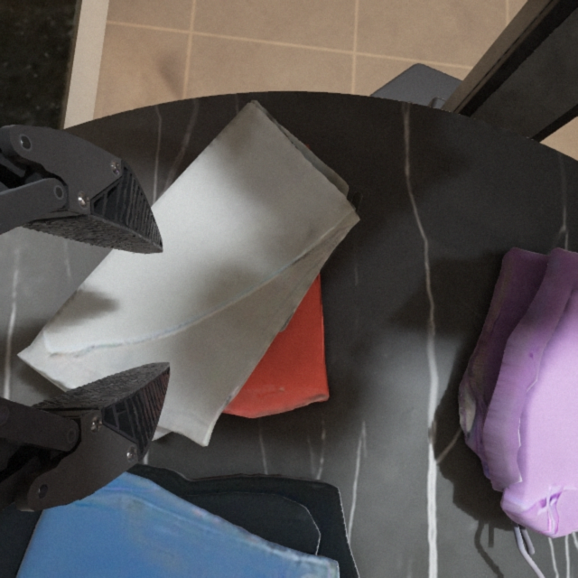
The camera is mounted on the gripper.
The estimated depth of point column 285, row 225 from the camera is 31.4 cm.
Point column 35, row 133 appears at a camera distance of 10.7 cm.
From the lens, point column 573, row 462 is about 34.9 cm away.
